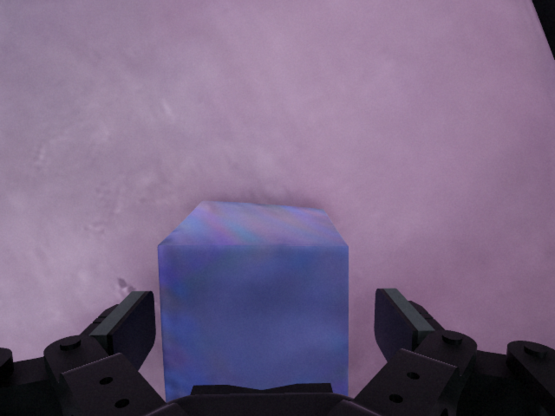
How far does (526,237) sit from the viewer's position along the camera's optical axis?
0.686 feet

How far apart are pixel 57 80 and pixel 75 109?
17 millimetres

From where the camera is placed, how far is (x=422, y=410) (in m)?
0.065

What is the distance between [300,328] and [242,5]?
158mm

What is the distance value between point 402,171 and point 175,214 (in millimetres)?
126

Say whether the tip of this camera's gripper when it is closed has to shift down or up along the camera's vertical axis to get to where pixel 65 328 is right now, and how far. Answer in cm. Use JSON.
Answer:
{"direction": "down", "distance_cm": 2.9}

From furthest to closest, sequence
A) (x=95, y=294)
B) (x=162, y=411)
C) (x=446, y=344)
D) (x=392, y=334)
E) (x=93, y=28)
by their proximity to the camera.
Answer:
(x=95, y=294) → (x=93, y=28) → (x=392, y=334) → (x=446, y=344) → (x=162, y=411)

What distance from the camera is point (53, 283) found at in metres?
0.207

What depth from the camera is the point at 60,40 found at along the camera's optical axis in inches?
7.40

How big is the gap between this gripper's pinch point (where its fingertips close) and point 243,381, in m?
0.029

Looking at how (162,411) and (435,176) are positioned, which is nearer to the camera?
(162,411)

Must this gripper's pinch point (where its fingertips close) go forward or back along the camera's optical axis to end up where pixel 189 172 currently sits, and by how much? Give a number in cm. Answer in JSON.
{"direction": "forward", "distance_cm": 5.0}

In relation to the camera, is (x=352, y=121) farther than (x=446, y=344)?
Yes

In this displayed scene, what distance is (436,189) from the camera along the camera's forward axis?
204 millimetres

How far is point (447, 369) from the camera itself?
0.253 ft

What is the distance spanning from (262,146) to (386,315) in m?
0.108

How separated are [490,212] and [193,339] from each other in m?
0.172

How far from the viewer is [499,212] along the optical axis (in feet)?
0.678

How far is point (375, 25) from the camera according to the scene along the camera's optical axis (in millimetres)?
190

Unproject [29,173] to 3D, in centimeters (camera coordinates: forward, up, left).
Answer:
(19.8, 1.8, 13.2)

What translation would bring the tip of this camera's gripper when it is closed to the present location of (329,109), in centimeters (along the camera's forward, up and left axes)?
(4.6, 9.2, -3.2)

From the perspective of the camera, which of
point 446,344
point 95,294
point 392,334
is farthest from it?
point 95,294

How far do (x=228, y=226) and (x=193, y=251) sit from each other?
2.7cm

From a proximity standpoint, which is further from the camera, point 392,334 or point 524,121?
point 524,121

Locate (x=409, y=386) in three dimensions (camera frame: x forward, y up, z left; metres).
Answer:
(0.072, -0.035, -0.026)

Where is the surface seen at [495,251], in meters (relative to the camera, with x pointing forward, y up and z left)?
(0.210, -0.025, -0.124)

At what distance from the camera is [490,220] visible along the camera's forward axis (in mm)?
207
